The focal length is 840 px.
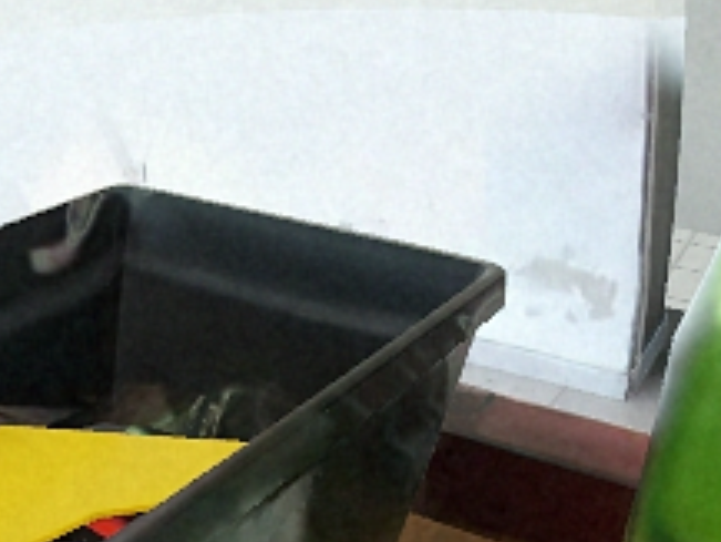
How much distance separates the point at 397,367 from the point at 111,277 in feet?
0.493

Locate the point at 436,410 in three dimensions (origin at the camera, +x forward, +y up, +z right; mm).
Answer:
(222, -37, 21)

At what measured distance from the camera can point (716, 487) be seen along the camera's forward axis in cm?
11.3

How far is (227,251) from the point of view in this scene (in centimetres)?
27.8

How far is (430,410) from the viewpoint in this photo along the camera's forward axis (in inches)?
8.61

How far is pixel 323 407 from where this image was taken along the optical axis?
16.5 centimetres

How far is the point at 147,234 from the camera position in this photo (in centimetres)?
29.6

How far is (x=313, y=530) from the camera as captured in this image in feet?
0.593

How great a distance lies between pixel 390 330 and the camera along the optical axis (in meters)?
0.244

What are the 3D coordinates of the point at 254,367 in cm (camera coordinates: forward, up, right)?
(26.1, -3.0, -3.3)

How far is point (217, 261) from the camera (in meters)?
0.278

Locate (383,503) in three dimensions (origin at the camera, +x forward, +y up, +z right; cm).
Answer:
(20.8, -5.9, 0.7)

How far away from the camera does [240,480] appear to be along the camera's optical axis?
144 mm
